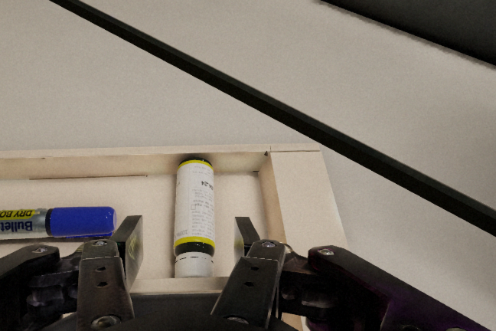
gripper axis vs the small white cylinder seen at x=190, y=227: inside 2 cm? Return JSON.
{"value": true}
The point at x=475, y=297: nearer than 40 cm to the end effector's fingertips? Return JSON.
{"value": true}
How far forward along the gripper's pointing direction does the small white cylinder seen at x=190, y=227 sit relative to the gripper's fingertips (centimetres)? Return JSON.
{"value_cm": 3.3}
